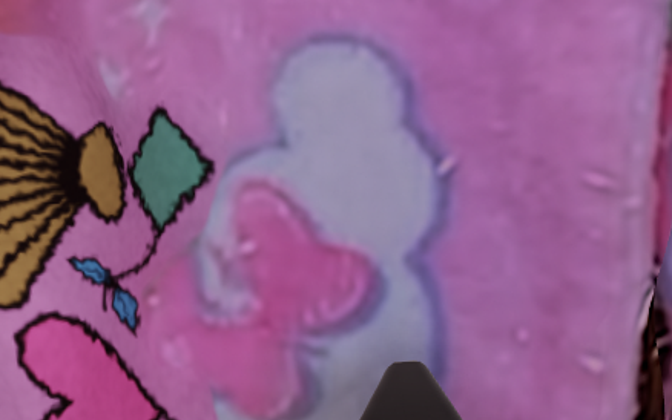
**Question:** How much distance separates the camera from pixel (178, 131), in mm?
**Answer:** 130 millimetres from the camera.

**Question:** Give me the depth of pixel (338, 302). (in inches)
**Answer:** 4.8 inches or so.

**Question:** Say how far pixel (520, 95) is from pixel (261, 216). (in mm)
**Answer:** About 39 millimetres, straight-line.

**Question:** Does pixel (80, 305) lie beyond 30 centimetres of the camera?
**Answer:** no

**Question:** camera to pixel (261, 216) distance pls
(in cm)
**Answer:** It's 12.4 centimetres away.

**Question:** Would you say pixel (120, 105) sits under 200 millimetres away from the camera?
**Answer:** yes

